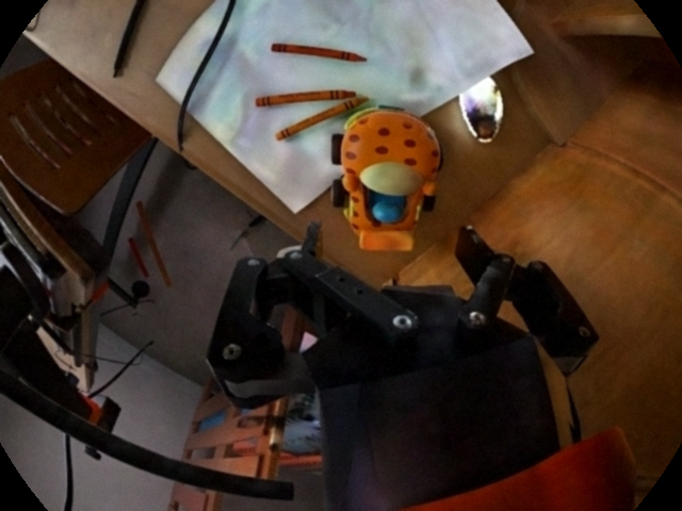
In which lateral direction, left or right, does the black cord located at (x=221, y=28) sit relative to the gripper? It's left for the black cord located at (x=221, y=28).
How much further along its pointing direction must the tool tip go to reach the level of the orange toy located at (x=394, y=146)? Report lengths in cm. About 4.1cm.
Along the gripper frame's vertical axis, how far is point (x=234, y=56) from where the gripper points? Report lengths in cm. Shift 13.3cm up.
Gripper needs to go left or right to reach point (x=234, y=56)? Should be left.
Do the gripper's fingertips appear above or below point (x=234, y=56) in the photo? In the photo, the gripper's fingertips are below point (x=234, y=56).
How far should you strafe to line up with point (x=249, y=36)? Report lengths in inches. Just about 4.4in to the left.
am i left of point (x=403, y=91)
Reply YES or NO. YES
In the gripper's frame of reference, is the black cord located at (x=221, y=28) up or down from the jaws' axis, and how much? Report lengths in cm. Move the gripper 16.3cm up.
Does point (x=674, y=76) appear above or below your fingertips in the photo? In the photo, point (x=674, y=76) is above the fingertips.
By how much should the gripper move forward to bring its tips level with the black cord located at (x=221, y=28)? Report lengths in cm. 8.0cm ahead.
